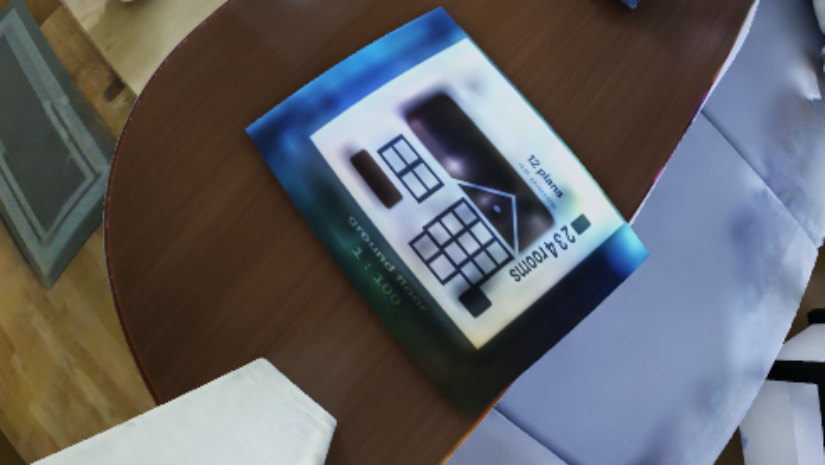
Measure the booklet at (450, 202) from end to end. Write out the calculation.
Physical size ≈ 18.3 cm
Edges: (338, 63), (560, 340)
Size in pixels = √((560 − 338)² + (340 − 63)²) = 355 px
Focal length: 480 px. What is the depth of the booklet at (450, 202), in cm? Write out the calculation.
Depth = focal length × physical size / size in pixels = 480 × 18.3 / 355 = 24.7 cm
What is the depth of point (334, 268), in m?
0.218
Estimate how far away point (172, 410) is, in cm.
9.3
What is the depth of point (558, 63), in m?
0.267
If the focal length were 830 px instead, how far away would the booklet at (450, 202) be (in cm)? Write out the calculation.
Depth = focal length × physical size / size in pixels = 830 × 18.3 / 355 = 42.8 cm
